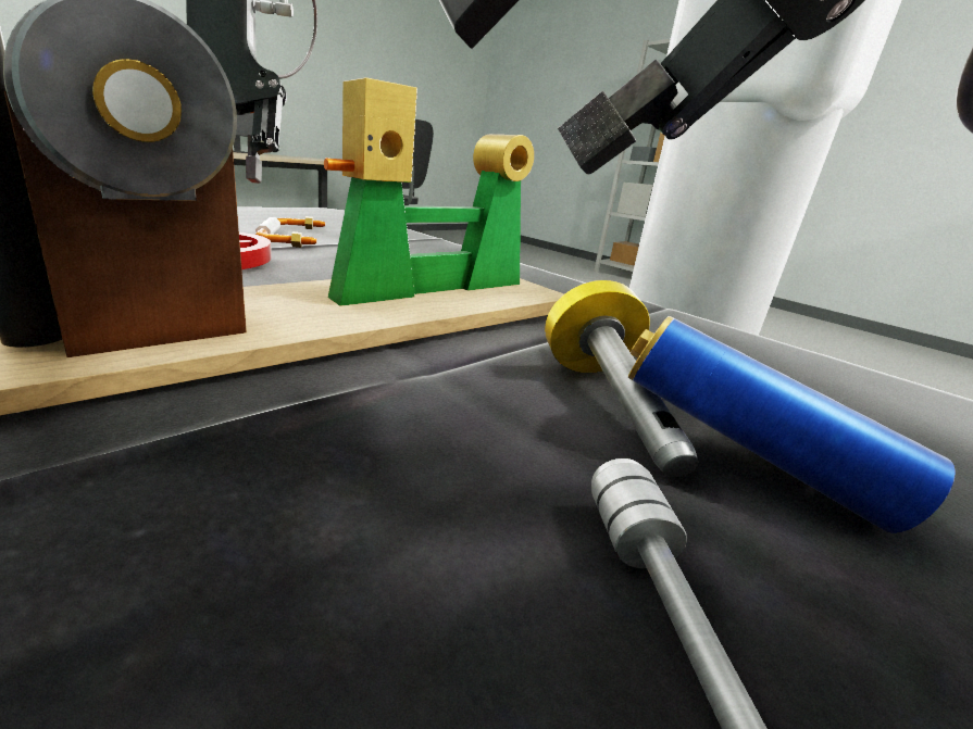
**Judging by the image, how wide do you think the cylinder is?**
27mm

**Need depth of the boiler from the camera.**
135mm

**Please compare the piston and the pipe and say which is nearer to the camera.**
the piston

